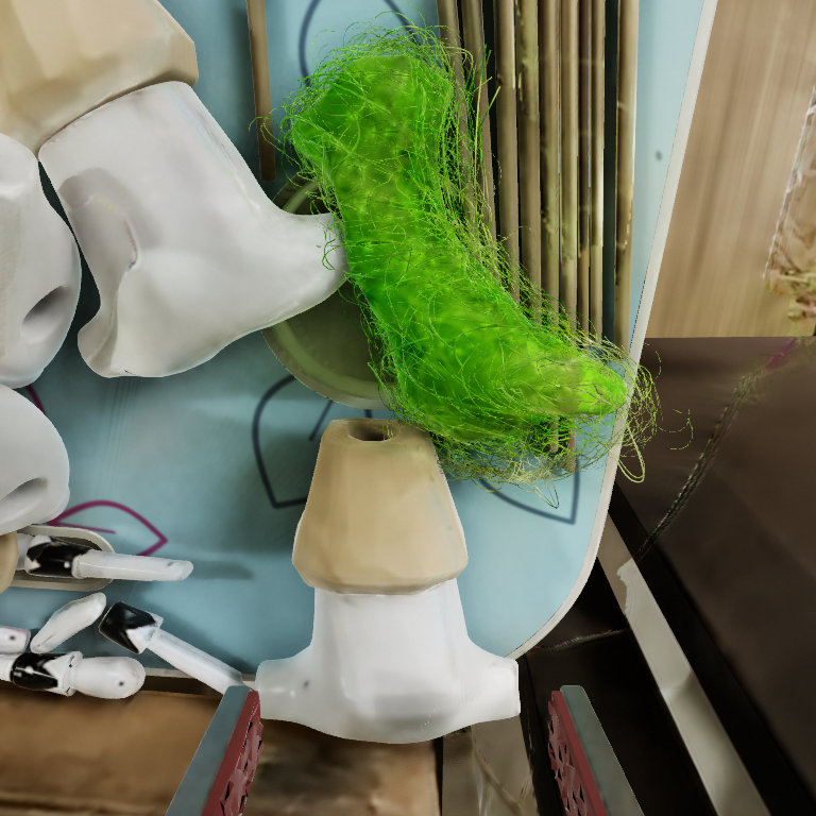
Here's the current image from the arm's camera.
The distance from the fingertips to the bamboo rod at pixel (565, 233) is 131 millimeters.
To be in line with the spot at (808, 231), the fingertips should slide 274 millimeters to the right.
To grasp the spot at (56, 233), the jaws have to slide left.
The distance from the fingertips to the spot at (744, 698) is 158 millimeters.
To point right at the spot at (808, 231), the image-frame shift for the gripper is up.
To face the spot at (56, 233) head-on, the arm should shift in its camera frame up.
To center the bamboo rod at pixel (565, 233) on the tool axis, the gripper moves 43 millimeters to the right and 116 millimeters up.
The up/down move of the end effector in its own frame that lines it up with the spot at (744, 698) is 51 millimeters down.
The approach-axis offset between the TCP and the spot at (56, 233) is 8 millimeters.
